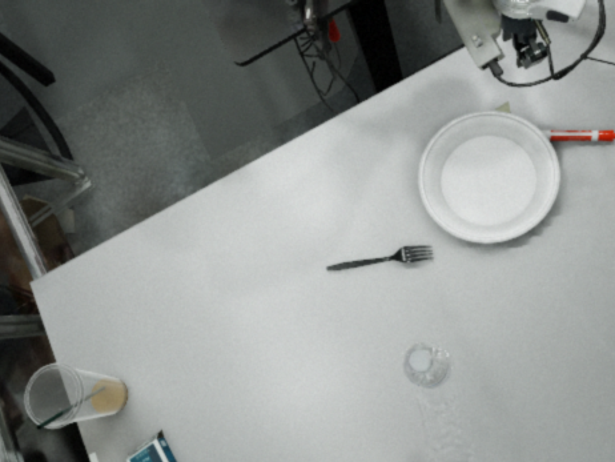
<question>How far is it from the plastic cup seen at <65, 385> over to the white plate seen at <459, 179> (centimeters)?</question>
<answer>~70.0 cm</answer>
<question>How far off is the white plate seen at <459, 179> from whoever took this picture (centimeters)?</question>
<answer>~114.7 cm</answer>
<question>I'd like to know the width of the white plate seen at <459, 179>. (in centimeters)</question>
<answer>~22.6 cm</answer>
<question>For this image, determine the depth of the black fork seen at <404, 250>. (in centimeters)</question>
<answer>~112.7 cm</answer>
